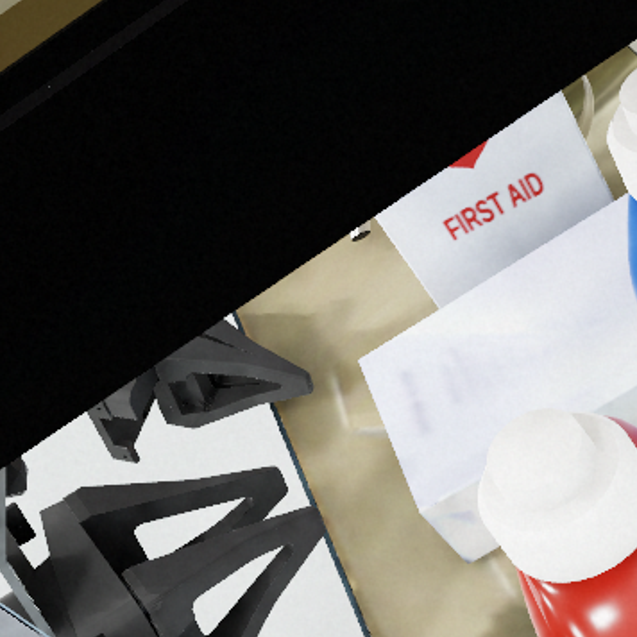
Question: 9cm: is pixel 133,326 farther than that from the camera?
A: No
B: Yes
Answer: B

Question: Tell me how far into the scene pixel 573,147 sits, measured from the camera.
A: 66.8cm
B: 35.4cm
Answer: A

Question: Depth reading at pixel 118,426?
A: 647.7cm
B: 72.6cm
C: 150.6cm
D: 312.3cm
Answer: B

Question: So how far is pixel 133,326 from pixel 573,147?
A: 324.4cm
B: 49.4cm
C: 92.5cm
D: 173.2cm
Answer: B

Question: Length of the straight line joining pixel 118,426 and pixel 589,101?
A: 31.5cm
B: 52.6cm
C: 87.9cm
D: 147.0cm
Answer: A

